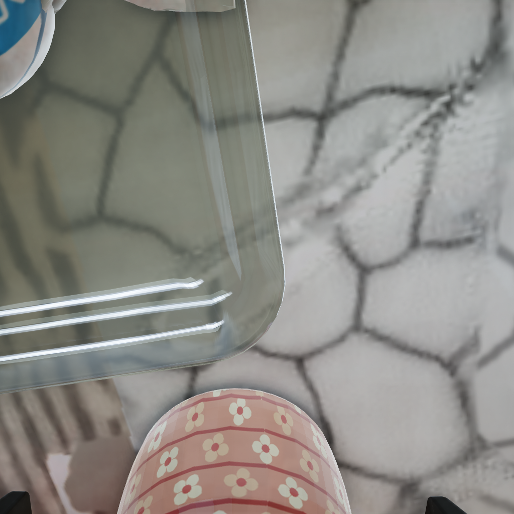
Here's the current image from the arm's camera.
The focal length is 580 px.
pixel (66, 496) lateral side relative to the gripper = Left.
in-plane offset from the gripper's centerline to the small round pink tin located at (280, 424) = Right 0.9 centimeters / up 1.2 centimeters.
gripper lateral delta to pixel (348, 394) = Right 2.5 centimeters.
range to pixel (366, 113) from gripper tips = 7.7 centimeters.
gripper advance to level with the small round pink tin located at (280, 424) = 1.1 centimeters.
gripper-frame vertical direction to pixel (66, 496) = Down.
